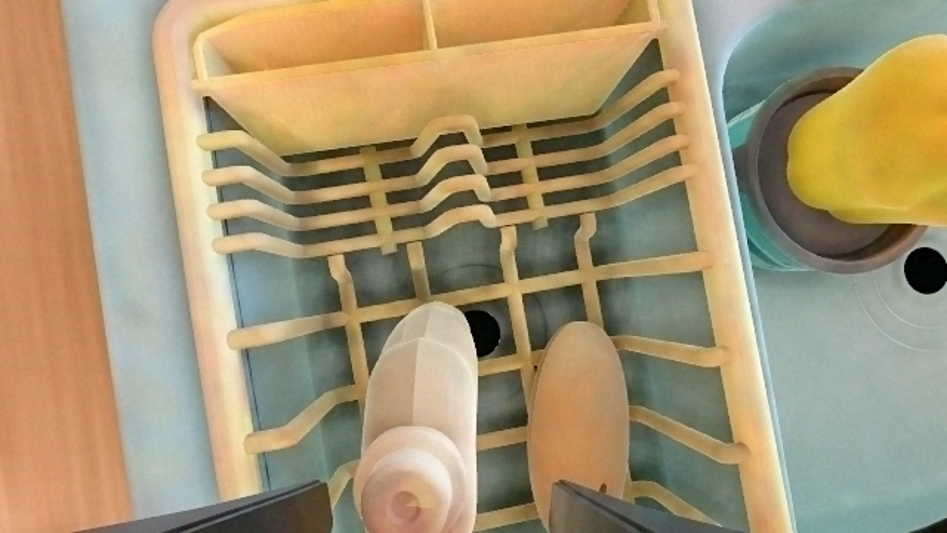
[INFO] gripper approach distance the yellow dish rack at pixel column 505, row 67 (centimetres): 7.4
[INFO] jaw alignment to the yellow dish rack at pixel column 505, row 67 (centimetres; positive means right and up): 1.4, 7.0
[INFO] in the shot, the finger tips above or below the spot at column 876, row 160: below
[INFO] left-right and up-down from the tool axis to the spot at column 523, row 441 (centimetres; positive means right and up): 2.3, -5.2
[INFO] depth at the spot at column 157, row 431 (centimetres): 13.4
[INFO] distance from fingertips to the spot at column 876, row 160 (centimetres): 12.9
